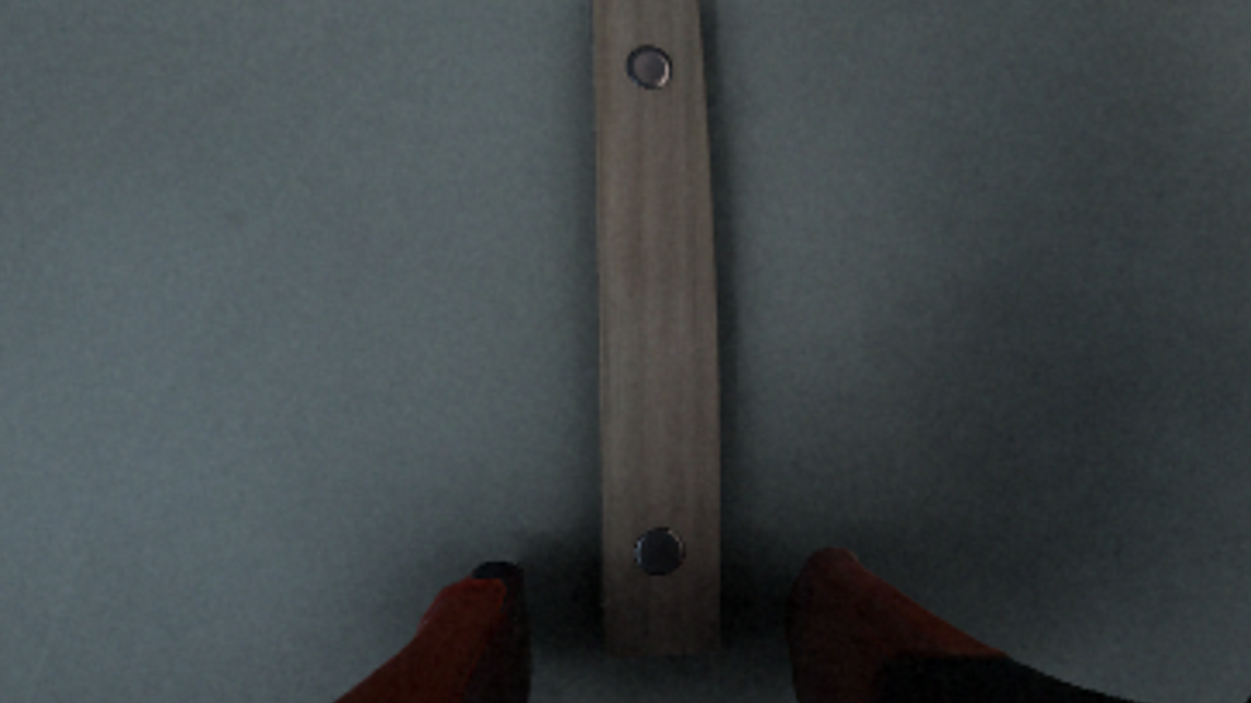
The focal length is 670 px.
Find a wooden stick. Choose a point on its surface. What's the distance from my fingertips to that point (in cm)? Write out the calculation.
Where the fingertips would meet: pixel (662, 615), depth ≈ 8.9 cm
Wooden stick: pixel (639, 322), depth ≈ 9.7 cm
Ahead = object depth − fingertip depth = 9.7 − 8.9 = 0.8 cm
Right of the fingertips ≈ -0.3 cm
Down from the fingertips ≈ -4.3 cm
Straight-line distance = √(ahead² + right² + down²) = √(0.8² + (-0.3)² + (-4.3)²) = 4.4 cm
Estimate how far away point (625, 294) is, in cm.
9.7
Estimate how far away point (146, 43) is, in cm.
10.5
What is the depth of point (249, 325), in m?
0.100
